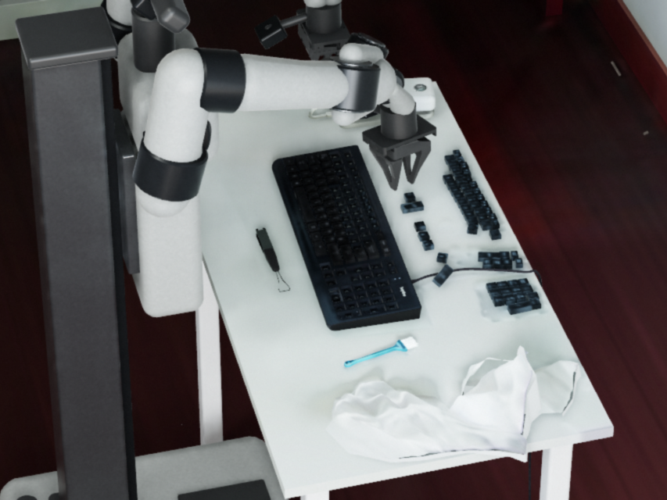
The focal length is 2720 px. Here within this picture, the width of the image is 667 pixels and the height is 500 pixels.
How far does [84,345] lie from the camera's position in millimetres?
4094

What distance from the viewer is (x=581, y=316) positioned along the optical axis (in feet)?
17.23

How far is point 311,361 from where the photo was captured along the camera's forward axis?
158.44 inches

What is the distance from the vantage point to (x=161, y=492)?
14.952 feet

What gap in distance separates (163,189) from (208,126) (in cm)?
12.5

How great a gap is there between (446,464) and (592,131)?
6.485 ft

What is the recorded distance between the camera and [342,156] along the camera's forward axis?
438.4 cm

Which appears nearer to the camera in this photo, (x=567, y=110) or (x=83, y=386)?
(x=83, y=386)

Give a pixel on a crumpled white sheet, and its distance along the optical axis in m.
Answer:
(517, 393), 3.910 m

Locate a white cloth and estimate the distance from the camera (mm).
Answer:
(381, 422), 3908 mm

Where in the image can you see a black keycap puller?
(267, 250)

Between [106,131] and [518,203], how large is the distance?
1.80m

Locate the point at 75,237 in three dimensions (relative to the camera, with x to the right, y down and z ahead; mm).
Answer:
(-377, -18, 3963)

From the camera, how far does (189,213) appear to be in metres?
3.95

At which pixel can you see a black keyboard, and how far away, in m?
(373, 283), 4.139 m

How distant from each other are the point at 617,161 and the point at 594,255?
0.32 m

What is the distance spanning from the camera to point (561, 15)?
606.9 centimetres

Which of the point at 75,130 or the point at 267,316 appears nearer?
the point at 75,130

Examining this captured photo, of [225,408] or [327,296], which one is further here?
[225,408]

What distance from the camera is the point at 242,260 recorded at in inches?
165.72

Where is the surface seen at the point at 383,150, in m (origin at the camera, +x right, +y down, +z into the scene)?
(0.078, -0.154, 4.207)
